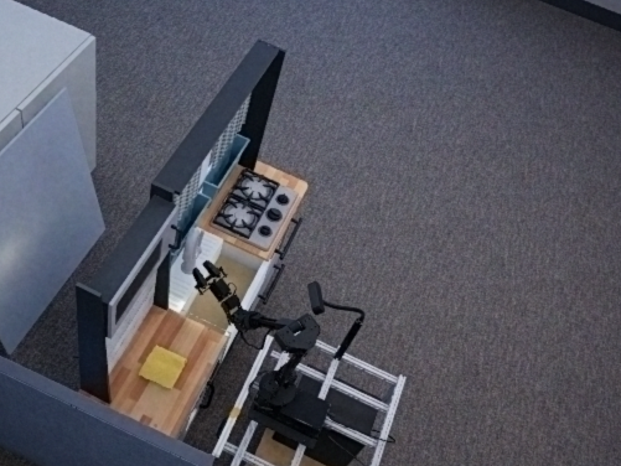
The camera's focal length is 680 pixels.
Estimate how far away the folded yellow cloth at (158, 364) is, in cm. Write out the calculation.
Physical size ~ 10.5 cm
Opposite edges: (146, 358), (179, 375)
Size in the image = sqrt((179 - 146)**2 + (375 - 358)**2) = 37 px
Depth = focal length * physical size / size in the image = 680 * 10.5 / 37 = 193.0 cm
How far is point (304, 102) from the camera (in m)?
3.474
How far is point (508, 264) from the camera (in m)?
3.052
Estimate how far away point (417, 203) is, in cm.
318.2
